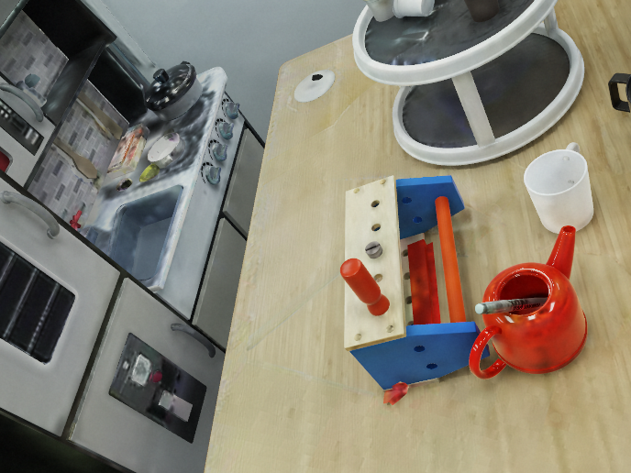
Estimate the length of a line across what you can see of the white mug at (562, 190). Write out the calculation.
Actual span ≈ 10.3 cm
Edges: (547, 153), (579, 229)
Apparent span = √((579 − 547)² + (229 − 153)²) = 82 px
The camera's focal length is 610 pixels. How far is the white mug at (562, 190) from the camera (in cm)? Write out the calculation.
Depth = focal length × actual span / apparent span = 610 × 10.3 / 82 = 76.6 cm
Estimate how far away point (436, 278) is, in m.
0.82
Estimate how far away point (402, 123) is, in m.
1.02
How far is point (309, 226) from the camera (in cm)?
100.2
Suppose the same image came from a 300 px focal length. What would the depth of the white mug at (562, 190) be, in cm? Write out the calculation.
Depth = focal length × actual span / apparent span = 300 × 10.3 / 82 = 37.7 cm
